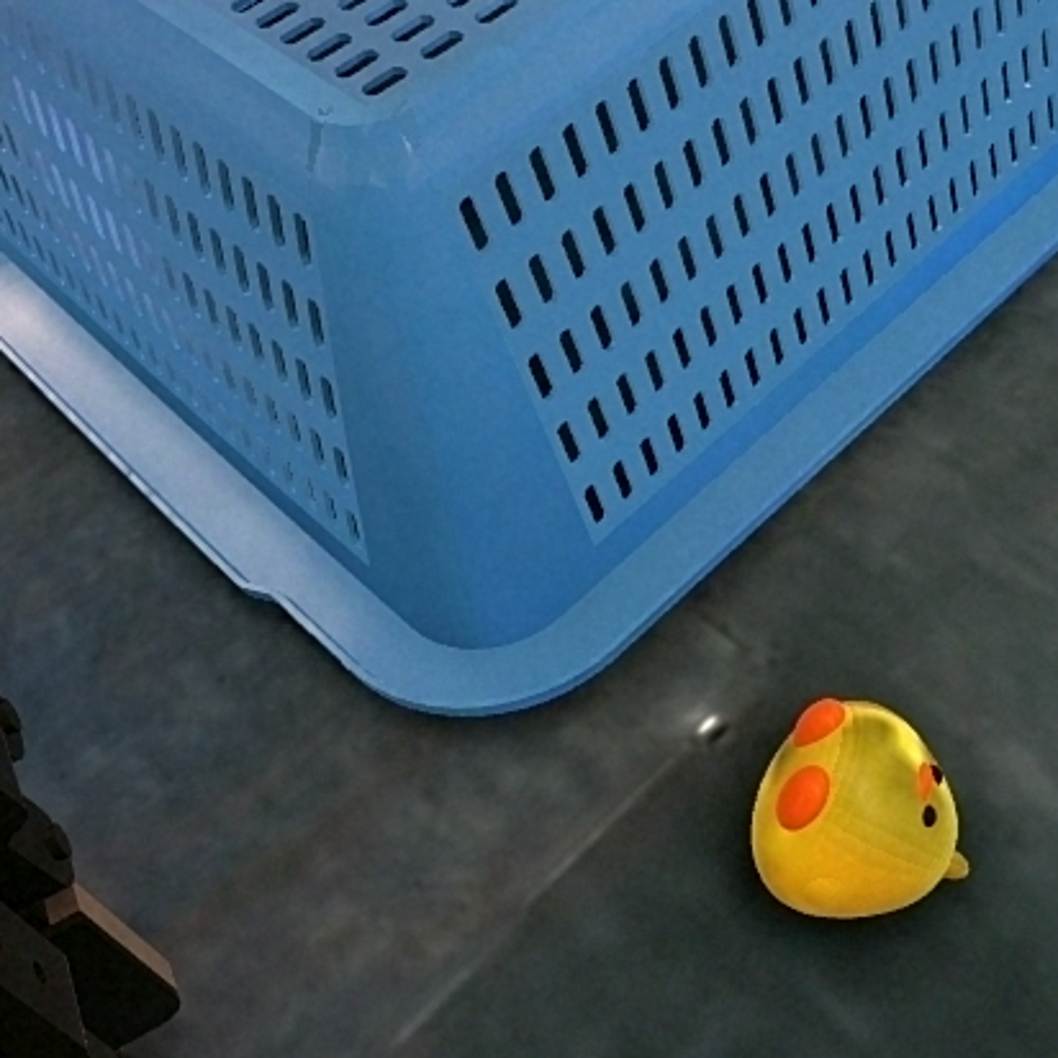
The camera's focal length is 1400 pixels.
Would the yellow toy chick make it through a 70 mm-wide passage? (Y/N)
Y
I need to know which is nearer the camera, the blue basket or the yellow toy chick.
the yellow toy chick
